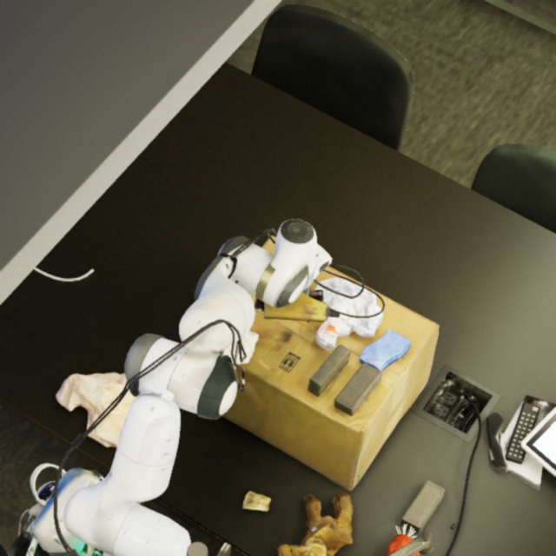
- From where the camera is, is the point at [129, 368] the more distant one compared to the brown plush animal located at [331, 532]? Reply YES or NO.
- NO
- Can you tell how far the grey duster located at [433, 498] is from the camera? Reply in plain English.
- The image puts the grey duster located at [433, 498] at a depth of 3.90 m.
- What's the z-distance of the point at [45, 347] from the camera? Reply in plain English.
- From the lens, the point at [45, 347] is about 4.12 m away.
- Tell me the distance from the camera to the point at [525, 282]. Reply in plain English.
- The distance between the lens and the point at [525, 282] is 4.30 m.
